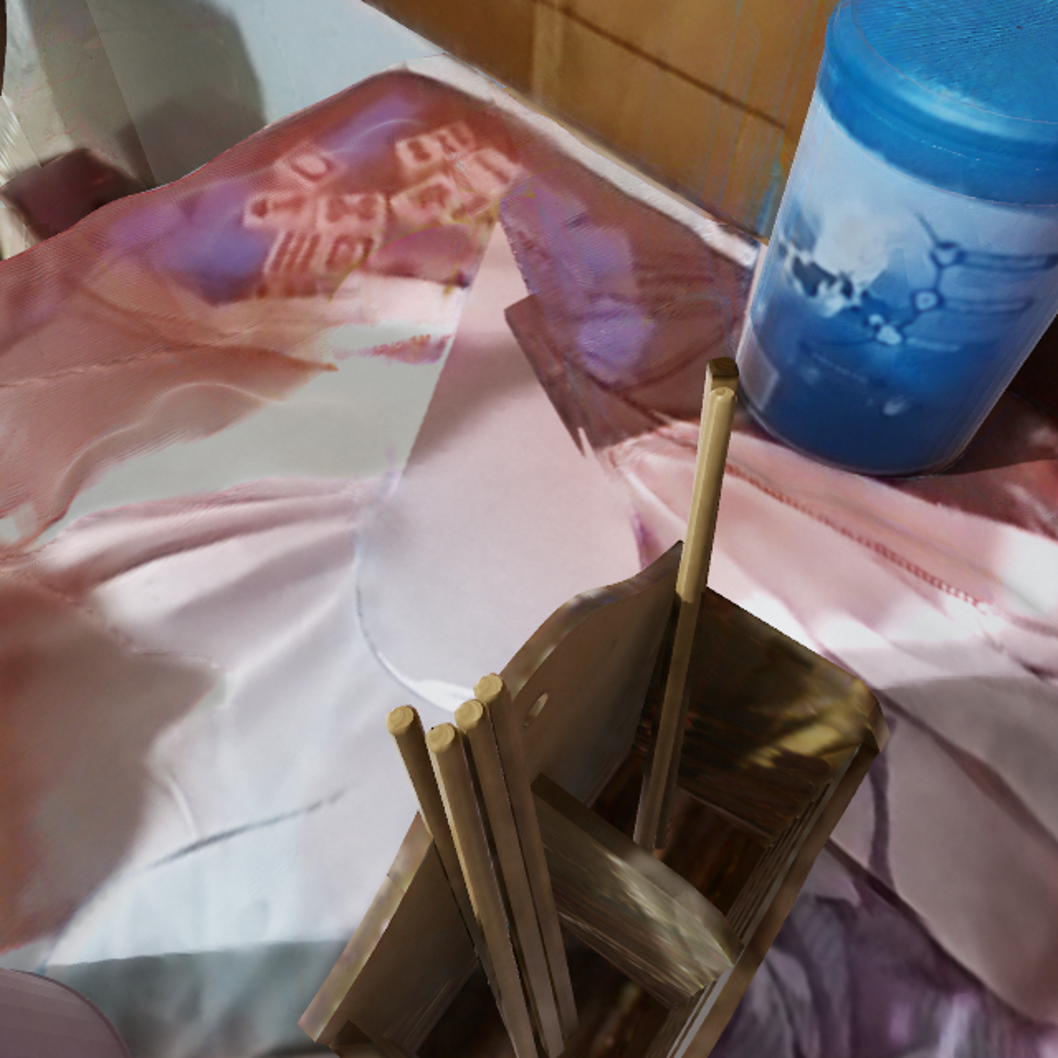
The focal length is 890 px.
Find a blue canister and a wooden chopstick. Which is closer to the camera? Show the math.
Blue canister: at (878, 271), depth: about 33.4 cm
Wooden chopstick: at (647, 817), depth: about 27.8 cm
Comparison: 27.8 < 33.4
Answer: wooden chopstick
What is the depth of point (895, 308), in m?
0.342
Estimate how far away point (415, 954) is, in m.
0.204
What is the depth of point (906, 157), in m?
0.301
